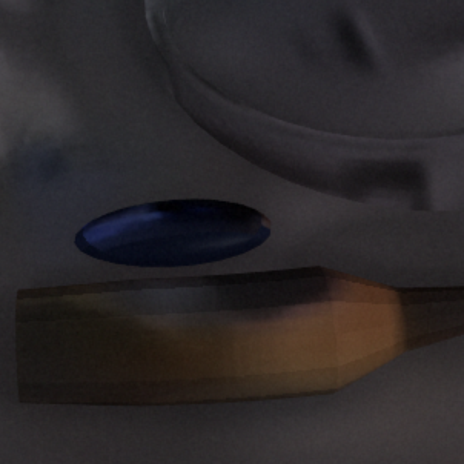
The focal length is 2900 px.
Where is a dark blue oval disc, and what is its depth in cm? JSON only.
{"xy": [182, 220], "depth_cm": 46.9}
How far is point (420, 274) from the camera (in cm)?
47.0
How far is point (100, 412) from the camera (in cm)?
44.3
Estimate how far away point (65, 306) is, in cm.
44.0
